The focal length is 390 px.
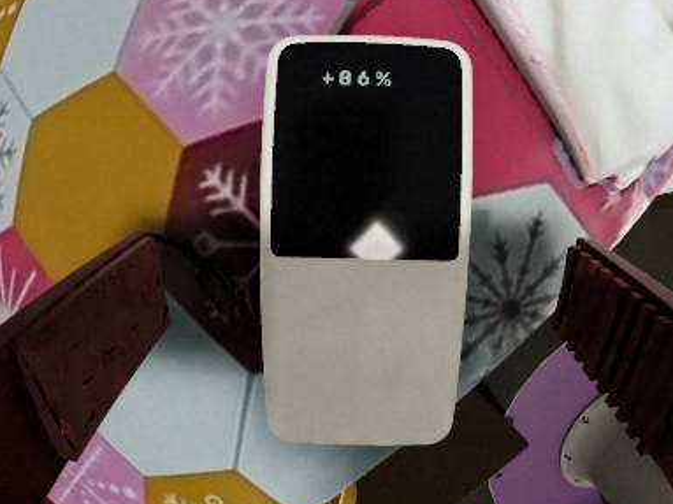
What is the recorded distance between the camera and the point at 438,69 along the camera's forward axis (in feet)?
0.364

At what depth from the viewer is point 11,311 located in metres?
0.163

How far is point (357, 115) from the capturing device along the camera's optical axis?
0.114m

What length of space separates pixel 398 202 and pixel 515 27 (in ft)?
0.284

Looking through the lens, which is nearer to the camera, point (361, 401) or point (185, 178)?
point (361, 401)

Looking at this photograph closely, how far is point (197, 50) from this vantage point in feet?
0.475

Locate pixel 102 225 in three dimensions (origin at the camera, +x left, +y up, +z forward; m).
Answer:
(0.106, 0.013, 0.155)

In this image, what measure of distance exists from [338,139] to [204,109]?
6.8cm

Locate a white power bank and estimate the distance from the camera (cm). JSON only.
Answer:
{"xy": [334, 255], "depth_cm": 11.9}

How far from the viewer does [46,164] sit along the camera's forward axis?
0.506 feet

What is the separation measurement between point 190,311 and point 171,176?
0.057 metres

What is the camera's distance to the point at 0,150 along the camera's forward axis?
155 mm

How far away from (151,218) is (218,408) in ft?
0.290

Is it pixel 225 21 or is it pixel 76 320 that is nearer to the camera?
pixel 76 320

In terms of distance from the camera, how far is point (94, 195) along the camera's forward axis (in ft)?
0.506

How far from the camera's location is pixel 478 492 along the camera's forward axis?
0.947m

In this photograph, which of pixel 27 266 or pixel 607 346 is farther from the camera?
pixel 27 266

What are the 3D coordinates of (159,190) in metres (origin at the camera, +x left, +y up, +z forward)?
(0.075, 0.026, 0.152)
